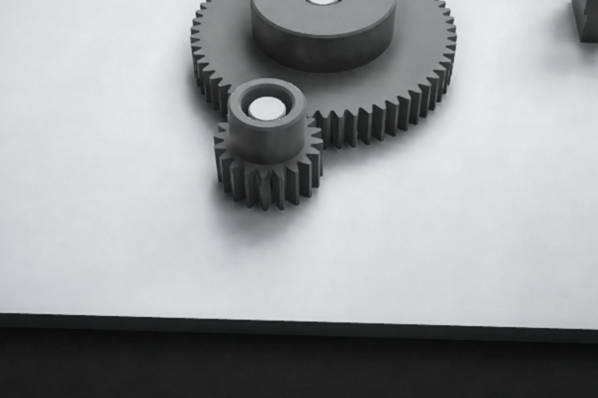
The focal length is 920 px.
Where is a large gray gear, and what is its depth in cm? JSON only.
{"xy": [396, 19], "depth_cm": 22.0}
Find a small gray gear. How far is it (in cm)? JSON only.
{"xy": [285, 155], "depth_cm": 18.5}
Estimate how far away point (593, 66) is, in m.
0.222
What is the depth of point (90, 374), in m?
0.172
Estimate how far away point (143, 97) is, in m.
0.217
